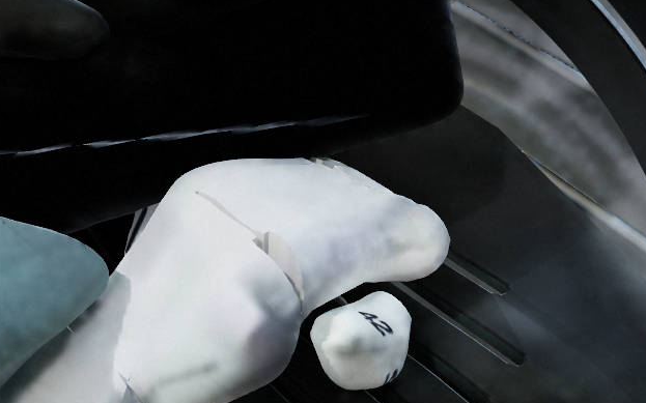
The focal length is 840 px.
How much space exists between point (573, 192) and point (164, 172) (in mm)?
356

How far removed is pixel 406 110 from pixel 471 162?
0.345 ft

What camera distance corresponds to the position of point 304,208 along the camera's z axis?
26.6 cm

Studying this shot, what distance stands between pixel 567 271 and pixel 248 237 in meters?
0.15

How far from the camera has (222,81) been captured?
295 millimetres

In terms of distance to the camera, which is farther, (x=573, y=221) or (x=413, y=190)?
(x=413, y=190)

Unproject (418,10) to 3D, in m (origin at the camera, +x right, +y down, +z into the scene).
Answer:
(0.035, -0.070, 0.308)

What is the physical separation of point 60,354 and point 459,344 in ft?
0.47

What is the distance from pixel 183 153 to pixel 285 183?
3.6cm

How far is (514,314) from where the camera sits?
0.32 meters

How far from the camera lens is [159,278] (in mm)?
246

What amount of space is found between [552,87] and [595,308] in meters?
0.26

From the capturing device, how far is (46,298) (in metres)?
0.21

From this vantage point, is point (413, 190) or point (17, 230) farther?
point (413, 190)

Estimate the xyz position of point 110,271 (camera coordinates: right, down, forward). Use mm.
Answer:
(-107, 35, 420)

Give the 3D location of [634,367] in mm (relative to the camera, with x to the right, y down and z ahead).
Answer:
(109, 58, 293)

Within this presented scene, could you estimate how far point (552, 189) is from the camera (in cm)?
38.4

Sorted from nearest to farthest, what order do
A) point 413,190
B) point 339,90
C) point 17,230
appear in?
1. point 17,230
2. point 339,90
3. point 413,190

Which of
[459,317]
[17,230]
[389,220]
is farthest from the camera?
[459,317]

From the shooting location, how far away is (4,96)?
28.0 centimetres

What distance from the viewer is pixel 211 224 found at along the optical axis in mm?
257

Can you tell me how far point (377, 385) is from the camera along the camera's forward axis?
28.4cm

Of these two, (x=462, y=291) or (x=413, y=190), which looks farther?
(x=413, y=190)
